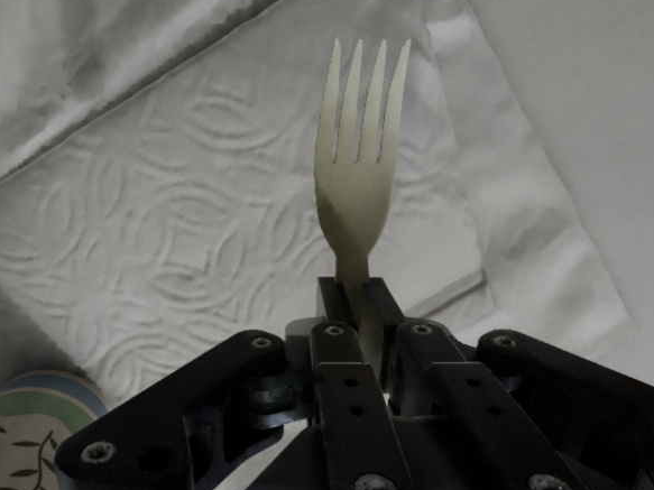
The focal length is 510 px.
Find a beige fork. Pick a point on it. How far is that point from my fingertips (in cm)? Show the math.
Where the fingertips would meet: pixel (347, 304), depth ~ 17.3 cm
Beige fork: pixel (343, 214), depth ~ 16.0 cm
Forward = object depth - fingertip depth = 16.0 - 17.3 = -1.3 cm
Right of the fingertips ~ -0.3 cm
Down from the fingertips ~ -2.8 cm
Total distance = sqrt(forward**2 + right**2 + down**2) = sqrt((-1.3)**2 + (-0.3)**2 + (-2.8)**2) = 3.1 cm
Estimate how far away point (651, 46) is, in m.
0.20
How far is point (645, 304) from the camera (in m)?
0.24
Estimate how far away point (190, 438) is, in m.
0.11
